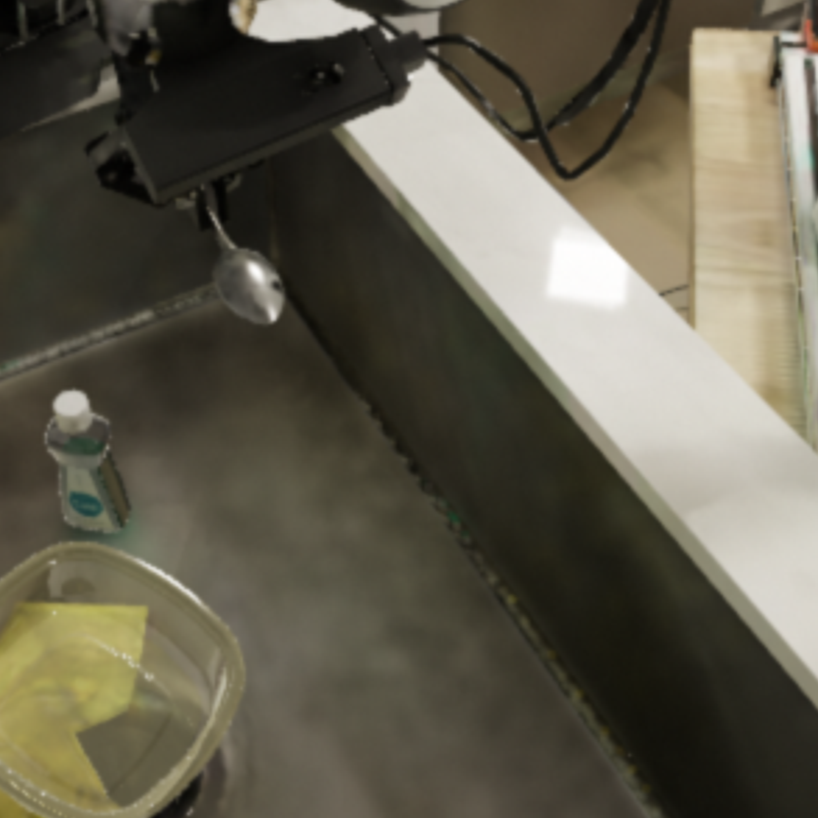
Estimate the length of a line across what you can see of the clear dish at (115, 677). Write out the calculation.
Real size ≈ 16.9 cm
Opposite edges: (8, 792), (169, 577)
Size in the image = √((169 − 8)² + (792 − 577)²) = 269 px
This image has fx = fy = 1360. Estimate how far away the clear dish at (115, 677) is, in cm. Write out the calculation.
Distance from the camera = focal length × real size / size in the image = 1360 × 16.9 / 269 = 85.4 cm
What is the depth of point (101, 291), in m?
1.07
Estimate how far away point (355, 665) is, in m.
0.88
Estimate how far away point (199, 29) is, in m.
0.66
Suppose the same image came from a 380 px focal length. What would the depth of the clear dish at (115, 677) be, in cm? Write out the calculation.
Distance from the camera = focal length × real size / size in the image = 380 × 16.9 / 269 = 23.9 cm
